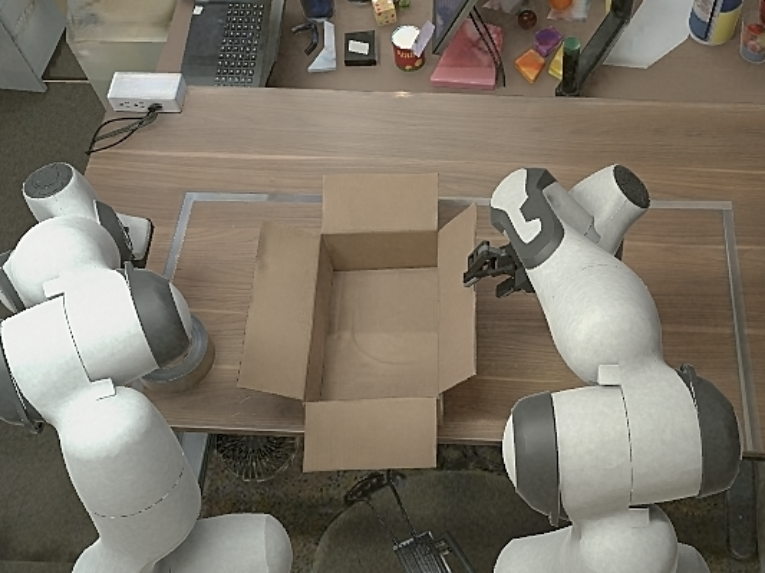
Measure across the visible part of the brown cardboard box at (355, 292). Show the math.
Real span ≈ 51.1 cm
Opposite edges: (355, 173), (355, 469)
Span in the image = 469 - 173 = 296 px
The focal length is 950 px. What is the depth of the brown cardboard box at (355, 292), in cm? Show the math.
Depth = focal length × real span / span in the image = 950 × 51.1 / 296 = 164.0 cm
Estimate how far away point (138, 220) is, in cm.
146.7
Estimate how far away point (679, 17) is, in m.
2.232
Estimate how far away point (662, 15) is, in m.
2.238
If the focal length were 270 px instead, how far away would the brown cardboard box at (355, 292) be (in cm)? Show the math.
Depth = focal length × real span / span in the image = 270 × 51.1 / 296 = 46.6 cm
